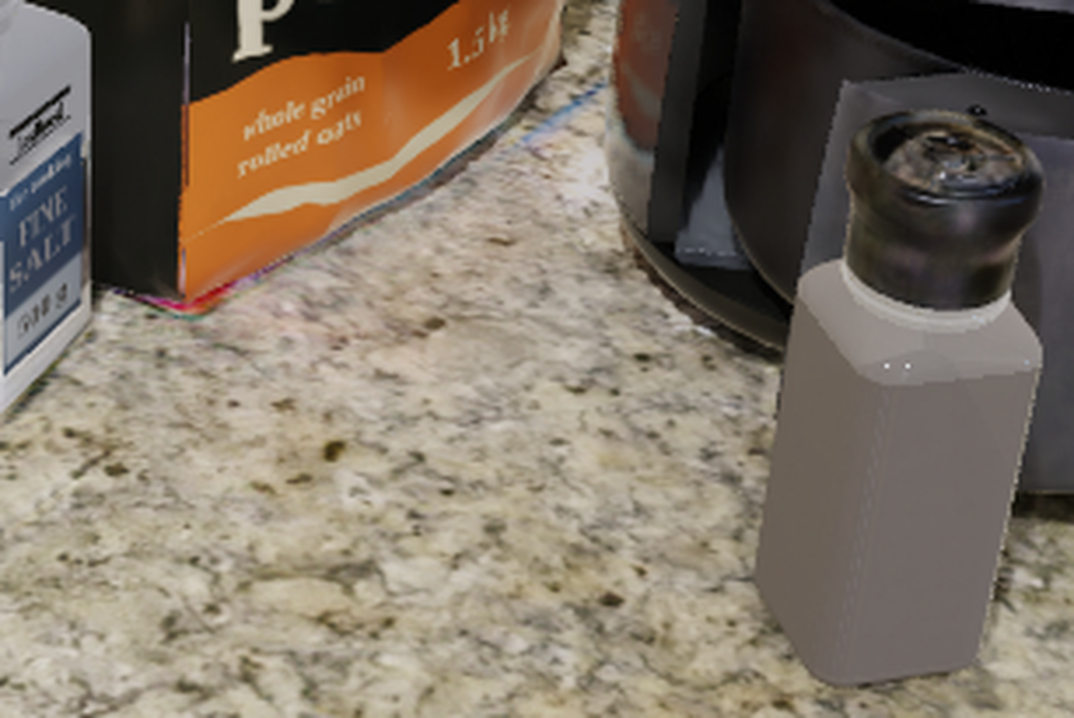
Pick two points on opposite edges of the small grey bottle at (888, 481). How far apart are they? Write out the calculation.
Real size: about 7.2 cm
Edge pixels: (769, 459), (1010, 505)
Size in the image = sqrt((1010 - 769)^2 + (505 - 459)^2) = 245 px
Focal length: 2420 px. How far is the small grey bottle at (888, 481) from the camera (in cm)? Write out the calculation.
Depth = focal length * real size / size in the image = 2420 * 7.2 / 245 = 71.1 cm
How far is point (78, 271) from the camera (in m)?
0.877
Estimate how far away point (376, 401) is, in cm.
86.4
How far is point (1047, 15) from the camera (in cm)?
94.1
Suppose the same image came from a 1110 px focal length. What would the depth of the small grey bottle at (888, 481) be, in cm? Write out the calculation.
Depth = focal length * real size / size in the image = 1110 * 7.2 / 245 = 32.6 cm
